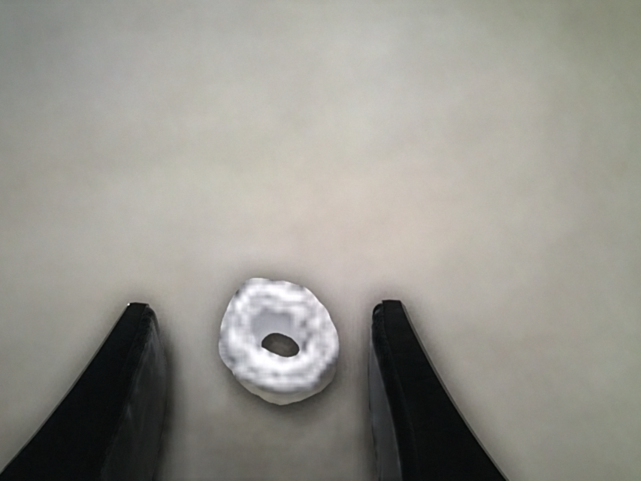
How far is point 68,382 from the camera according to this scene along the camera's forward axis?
0.128m

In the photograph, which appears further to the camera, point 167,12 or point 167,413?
point 167,12

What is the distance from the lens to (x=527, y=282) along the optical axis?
0.134 meters

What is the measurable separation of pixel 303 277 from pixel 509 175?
0.162ft

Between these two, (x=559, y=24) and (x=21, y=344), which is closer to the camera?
(x=21, y=344)

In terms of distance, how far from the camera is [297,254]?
136 mm

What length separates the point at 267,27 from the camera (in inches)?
6.00

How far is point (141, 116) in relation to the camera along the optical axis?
146 mm

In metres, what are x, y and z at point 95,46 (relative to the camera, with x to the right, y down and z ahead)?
(-0.052, -0.045, 0.151)

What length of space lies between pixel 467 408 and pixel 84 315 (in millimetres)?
78

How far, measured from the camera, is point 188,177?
141mm

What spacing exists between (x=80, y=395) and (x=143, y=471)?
23mm

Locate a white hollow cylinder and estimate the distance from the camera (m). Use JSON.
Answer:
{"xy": [298, 308], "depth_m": 0.108}

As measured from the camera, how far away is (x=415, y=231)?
0.449ft

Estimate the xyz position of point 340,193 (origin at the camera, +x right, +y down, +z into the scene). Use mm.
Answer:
(4, -10, 140)

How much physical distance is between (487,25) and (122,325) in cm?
10.5

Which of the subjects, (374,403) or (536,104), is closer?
(374,403)

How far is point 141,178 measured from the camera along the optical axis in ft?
0.463
